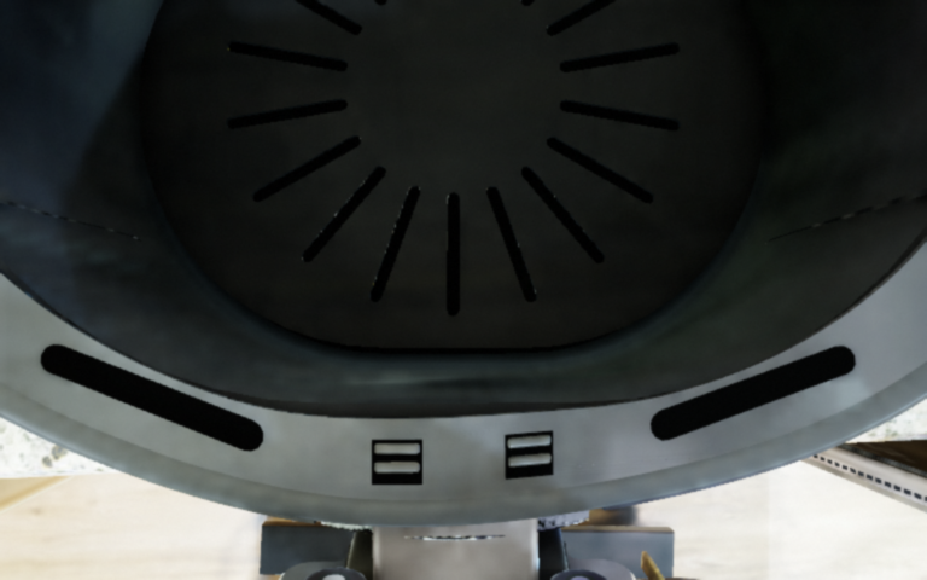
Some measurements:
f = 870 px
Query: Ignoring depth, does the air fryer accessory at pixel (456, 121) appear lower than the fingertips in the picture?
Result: no
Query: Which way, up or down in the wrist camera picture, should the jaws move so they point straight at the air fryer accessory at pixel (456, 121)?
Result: up
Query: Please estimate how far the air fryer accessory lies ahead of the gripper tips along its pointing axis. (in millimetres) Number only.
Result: 108
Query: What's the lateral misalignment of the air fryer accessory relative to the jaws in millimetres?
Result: left: 1
